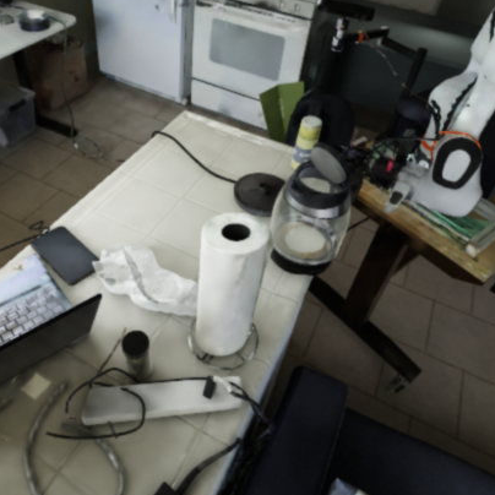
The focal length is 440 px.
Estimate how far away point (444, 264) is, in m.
1.350
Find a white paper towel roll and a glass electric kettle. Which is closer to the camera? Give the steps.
White paper towel roll: at (235, 281), depth ≈ 64.8 cm
Glass electric kettle: at (303, 199), depth ≈ 83.6 cm
Compare the depths: 64.8 < 83.6
Answer: white paper towel roll
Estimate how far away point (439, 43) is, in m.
2.410
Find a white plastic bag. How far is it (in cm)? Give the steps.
Pixel: (161, 288)
Opposite edges: (137, 304), (157, 263)
Size in the image = √((157 − 137)² + (304 − 263)²) = 46 px
Physical size ≈ 9.3 cm
Depth = focal length × physical size / size in the image = 440 × 9.3 / 46 = 89.0 cm
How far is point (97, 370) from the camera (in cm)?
76.8
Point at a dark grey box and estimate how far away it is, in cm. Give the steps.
Pixel: (58, 248)
Opposite edges: (51, 268), (79, 240)
Size in the image = √((79 − 51)² + (268 − 240)²) = 40 px
Physical size ≈ 8.6 cm
Depth = focal length × physical size / size in the image = 440 × 8.6 / 40 = 94.6 cm
